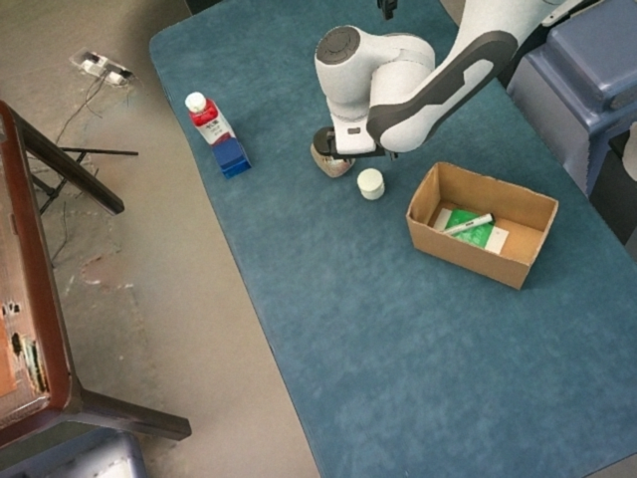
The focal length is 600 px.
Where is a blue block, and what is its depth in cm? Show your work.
Pixel: (239, 161)
Opposite edges: (223, 141), (239, 174)
Apparent size = √((239 − 223)² + (174 − 141)²) = 37 px
True size ≈ 8.4 cm
Distance from the camera = focal length × true size ÷ apparent size = 600 × 8.4 ÷ 37 = 136.2 cm
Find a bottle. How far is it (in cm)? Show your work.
Pixel: (214, 121)
Opposite edges: (200, 132), (223, 116)
Apparent size = √((223 − 200)² + (132 − 116)²) = 28 px
True size ≈ 6.5 cm
Distance from the camera = focal length × true size ÷ apparent size = 600 × 6.5 ÷ 28 = 139.3 cm
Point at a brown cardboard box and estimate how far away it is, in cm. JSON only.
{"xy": [523, 221], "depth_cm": 119.5}
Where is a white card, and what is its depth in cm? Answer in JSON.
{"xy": [494, 243], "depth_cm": 120.7}
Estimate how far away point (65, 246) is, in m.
2.389
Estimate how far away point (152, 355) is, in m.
2.117
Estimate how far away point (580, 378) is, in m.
1.080
